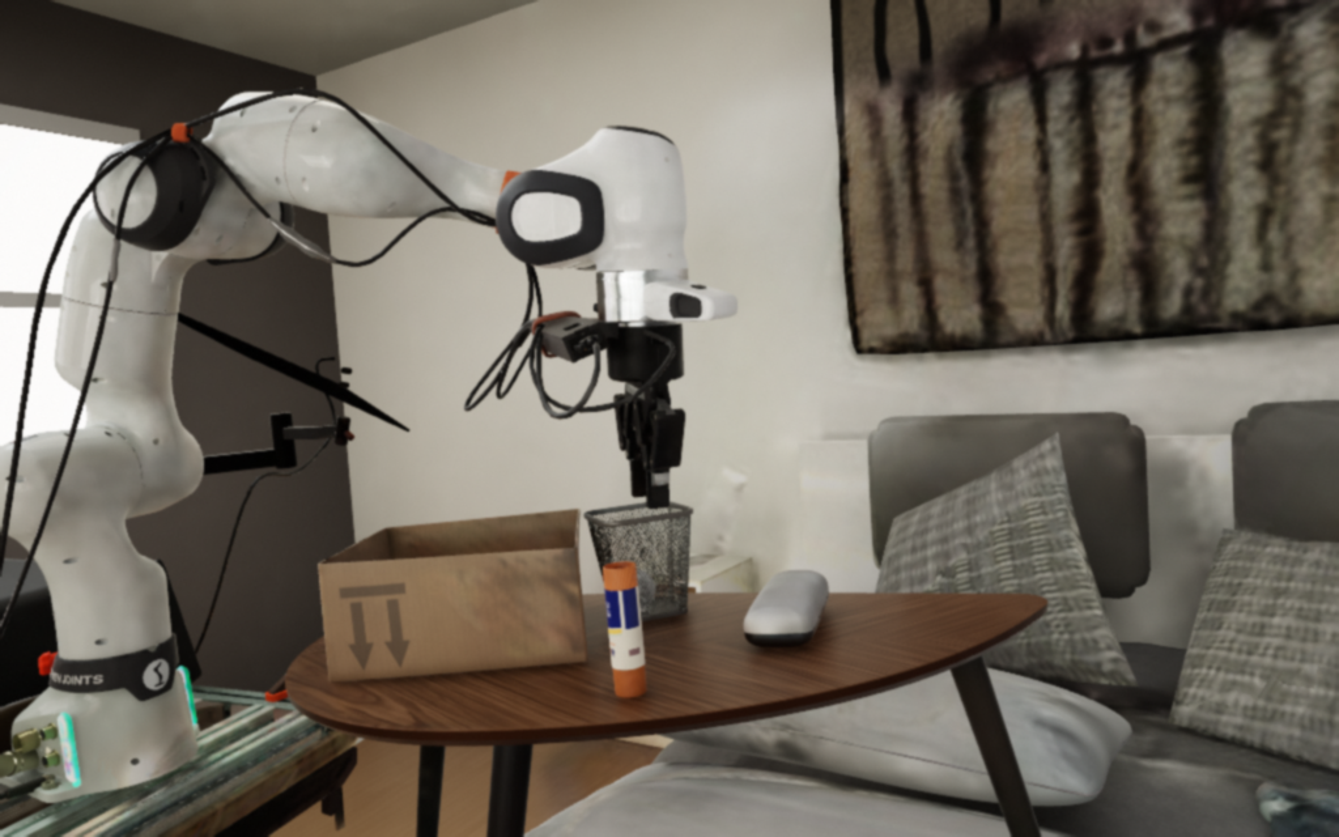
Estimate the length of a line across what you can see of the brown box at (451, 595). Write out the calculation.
True size ≈ 23.5 cm
Edge pixels: (321, 607), (581, 585)
Apparent size = sqrt((581 - 321)^2 + (607 - 585)^2) = 261 px
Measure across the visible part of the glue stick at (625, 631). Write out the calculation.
True size ≈ 8.4 cm
Edge pixels: (618, 562), (629, 669)
Apparent size = sqrt((629 - 618)^2 + (669 - 562)^2) = 108 px
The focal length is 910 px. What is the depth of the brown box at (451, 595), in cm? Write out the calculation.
Distance from the camera = focal length * true size / apparent size = 910 * 23.5 / 261 = 81.9 cm
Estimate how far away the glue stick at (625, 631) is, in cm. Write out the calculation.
Distance from the camera = focal length * true size / apparent size = 910 * 8.4 / 108 = 70.8 cm
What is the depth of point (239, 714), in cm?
121.8
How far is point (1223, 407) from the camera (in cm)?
206.6
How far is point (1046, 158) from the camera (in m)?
2.202
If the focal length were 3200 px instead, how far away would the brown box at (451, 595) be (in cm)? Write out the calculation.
Distance from the camera = focal length * true size / apparent size = 3200 * 23.5 / 261 = 288.1 cm
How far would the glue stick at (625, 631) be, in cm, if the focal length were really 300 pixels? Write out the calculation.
Distance from the camera = focal length * true size / apparent size = 300 * 8.4 / 108 = 23.3 cm
